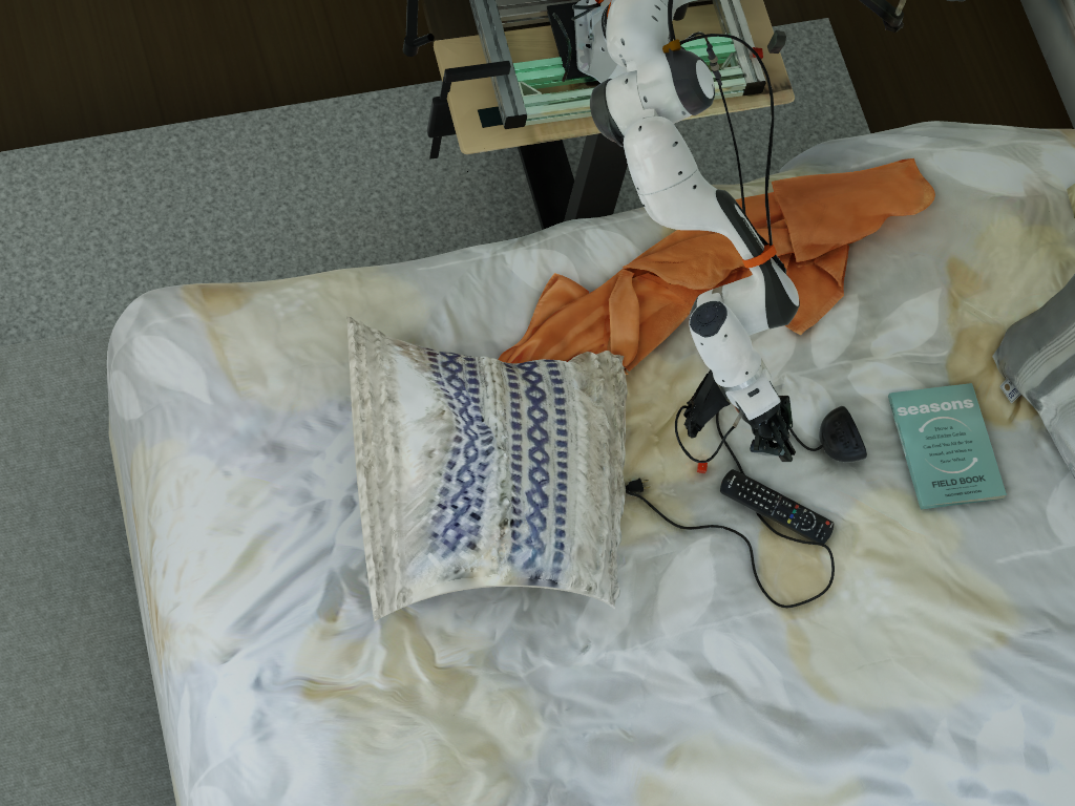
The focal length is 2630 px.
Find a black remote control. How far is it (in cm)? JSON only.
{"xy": [793, 517], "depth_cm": 468.4}
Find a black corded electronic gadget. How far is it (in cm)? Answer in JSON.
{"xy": [842, 438], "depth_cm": 473.9}
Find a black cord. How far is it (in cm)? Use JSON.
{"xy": [631, 487], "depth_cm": 467.5}
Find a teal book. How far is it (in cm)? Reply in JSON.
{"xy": [935, 443], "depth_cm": 477.8}
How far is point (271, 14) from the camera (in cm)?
580.6
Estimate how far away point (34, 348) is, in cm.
537.8
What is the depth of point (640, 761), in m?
4.452
